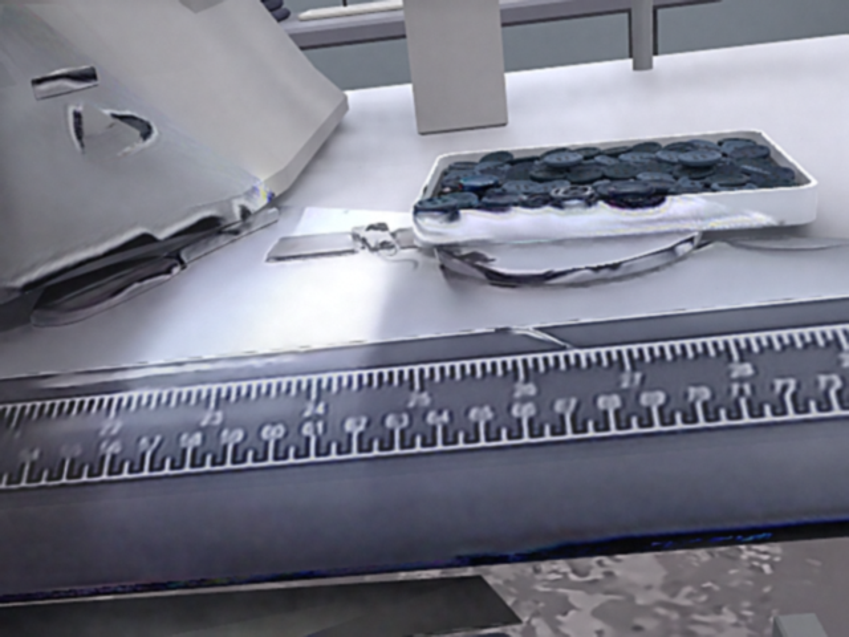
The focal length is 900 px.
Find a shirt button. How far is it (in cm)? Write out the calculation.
Pixel: (478, 182)
Edge pixels: (457, 183), (498, 183)
Size in the image = 498 − 457 = 41 px
Actual size ≈ 1.4 cm
Depth = focal length × actual size / size in the image = 900 × 1.4 / 41 = 30.7 cm
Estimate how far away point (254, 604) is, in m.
0.298
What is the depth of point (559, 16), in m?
1.603
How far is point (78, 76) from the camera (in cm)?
26.7
